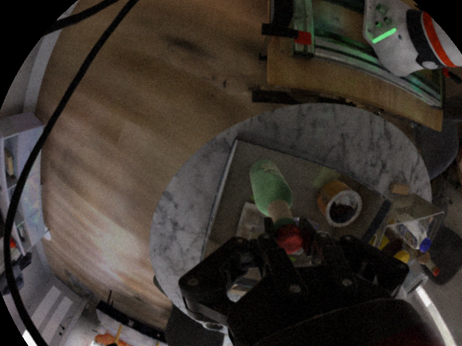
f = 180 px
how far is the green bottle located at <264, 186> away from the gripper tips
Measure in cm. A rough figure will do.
6
